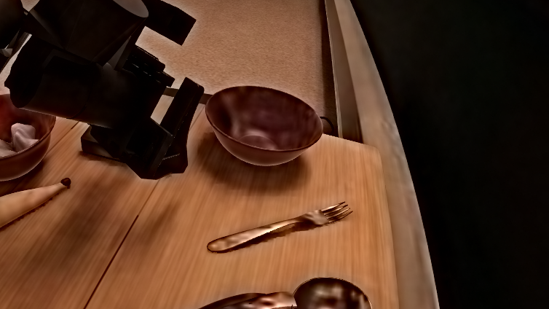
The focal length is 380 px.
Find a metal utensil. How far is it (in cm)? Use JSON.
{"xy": [311, 218], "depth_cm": 43.6}
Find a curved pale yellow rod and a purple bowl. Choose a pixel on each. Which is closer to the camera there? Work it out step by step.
Curved pale yellow rod: at (1, 210), depth ≈ 34.9 cm
Purple bowl: at (271, 117), depth ≈ 57.2 cm
Comparison: 34.9 < 57.2
Closer to the camera: curved pale yellow rod
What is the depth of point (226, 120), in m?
0.549
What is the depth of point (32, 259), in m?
0.332
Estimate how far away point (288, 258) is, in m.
0.390
